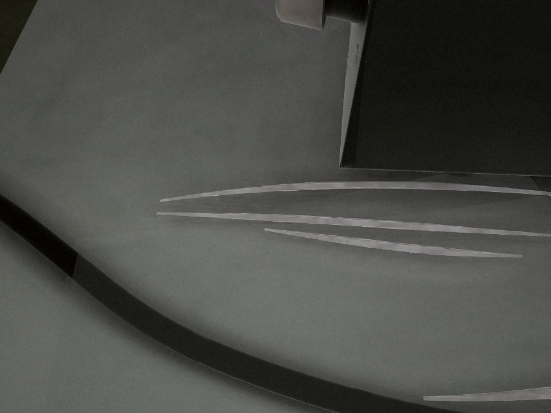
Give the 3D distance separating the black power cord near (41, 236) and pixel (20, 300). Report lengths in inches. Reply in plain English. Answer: The segment joining the black power cord near (41, 236) and pixel (20, 300) has a length of 0.7 in.
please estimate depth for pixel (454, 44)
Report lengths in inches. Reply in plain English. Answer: Looking through the camera, pixel (454, 44) is about 5.5 in away.
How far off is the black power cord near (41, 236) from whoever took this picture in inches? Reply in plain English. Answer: The black power cord near (41, 236) appears at a camera distance of 7.5 in.
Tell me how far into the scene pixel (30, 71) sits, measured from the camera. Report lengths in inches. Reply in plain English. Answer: Relative to the camera, pixel (30, 71) sits at a depth of 9.6 in.
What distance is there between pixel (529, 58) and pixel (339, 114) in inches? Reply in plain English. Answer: The direct distance between pixel (529, 58) and pixel (339, 114) works out to 3.4 in.
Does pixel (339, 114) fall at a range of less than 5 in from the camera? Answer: No
